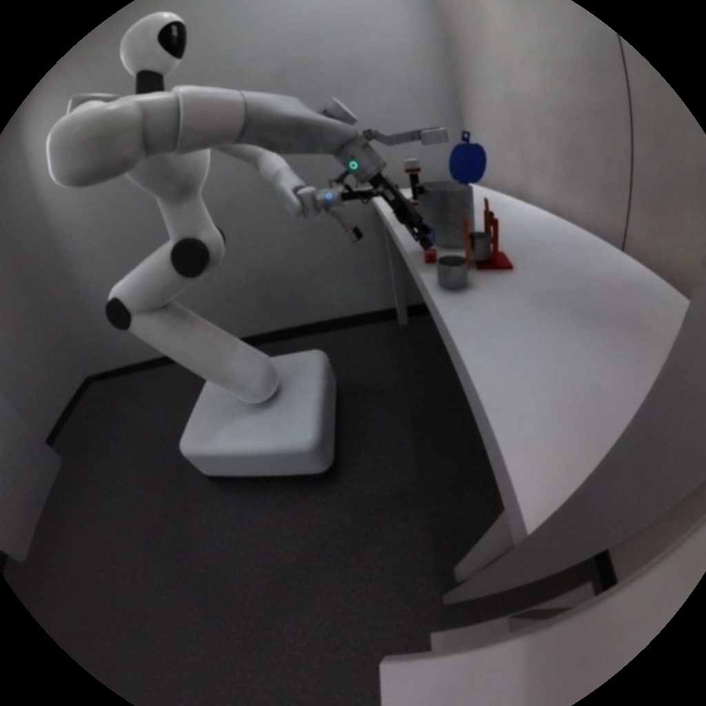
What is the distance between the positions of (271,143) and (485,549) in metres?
0.665

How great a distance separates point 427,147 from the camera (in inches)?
41.98

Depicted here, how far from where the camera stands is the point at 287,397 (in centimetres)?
96.5

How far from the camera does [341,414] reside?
1208 mm

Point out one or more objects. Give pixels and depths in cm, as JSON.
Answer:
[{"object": "red stand", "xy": [503, 264], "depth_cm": 41.4}]

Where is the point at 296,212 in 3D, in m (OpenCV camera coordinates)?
(-0.164, -0.409, 0.756)

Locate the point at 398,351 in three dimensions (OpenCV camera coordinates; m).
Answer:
(0.231, -0.009, 1.450)

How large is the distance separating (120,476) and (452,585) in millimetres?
1641

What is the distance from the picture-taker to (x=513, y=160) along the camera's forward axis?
736mm

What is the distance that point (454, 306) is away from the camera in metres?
0.358

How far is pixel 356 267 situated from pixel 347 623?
5.023 ft

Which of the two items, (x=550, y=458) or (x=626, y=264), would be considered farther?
(x=626, y=264)

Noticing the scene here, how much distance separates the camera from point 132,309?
0.664 m

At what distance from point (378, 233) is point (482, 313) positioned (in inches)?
45.53

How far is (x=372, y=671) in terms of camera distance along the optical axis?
43.0cm

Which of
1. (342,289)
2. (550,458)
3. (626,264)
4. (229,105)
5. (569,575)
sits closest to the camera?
(550,458)

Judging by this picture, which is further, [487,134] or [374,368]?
[374,368]

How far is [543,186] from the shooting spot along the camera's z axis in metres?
0.636
